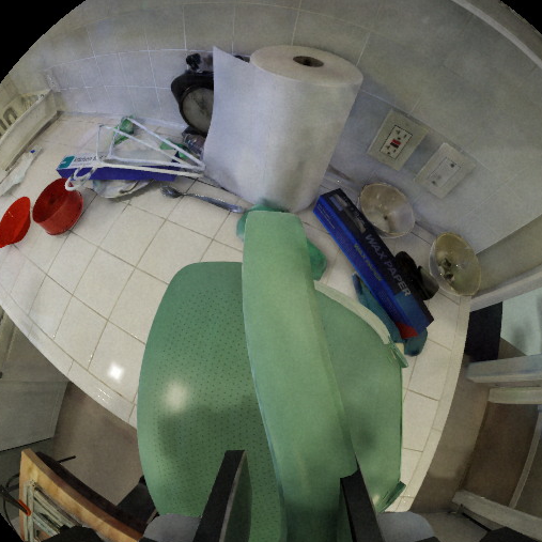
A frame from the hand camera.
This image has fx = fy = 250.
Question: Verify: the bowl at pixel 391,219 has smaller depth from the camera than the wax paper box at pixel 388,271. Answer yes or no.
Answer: no

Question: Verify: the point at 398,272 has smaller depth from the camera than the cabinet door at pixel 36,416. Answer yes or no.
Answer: yes

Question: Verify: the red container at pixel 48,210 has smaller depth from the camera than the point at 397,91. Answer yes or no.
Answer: no

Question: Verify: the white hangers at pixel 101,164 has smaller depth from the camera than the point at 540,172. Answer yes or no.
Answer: no

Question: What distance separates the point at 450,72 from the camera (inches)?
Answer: 8.5 inches

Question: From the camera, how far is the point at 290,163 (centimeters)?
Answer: 35.7 centimeters

